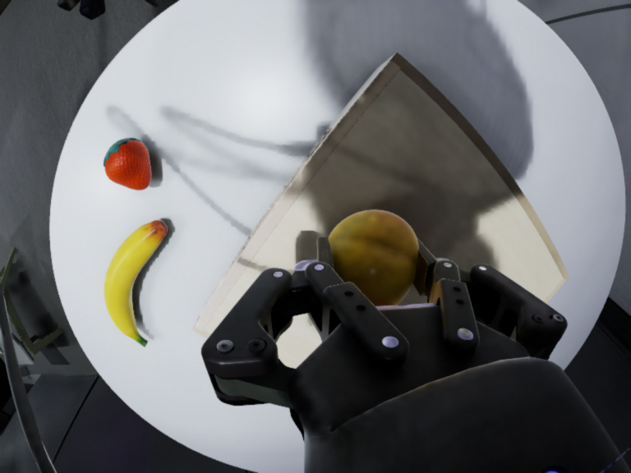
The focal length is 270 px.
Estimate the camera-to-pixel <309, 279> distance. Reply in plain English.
Roughly 4.7 in from the viewpoint.
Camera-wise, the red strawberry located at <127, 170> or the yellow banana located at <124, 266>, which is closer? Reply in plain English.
The red strawberry is nearer the lens.
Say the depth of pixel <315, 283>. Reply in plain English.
The camera is 4.4 in from pixel <315, 283>.
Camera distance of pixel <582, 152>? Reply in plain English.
Close to 8.4 in.
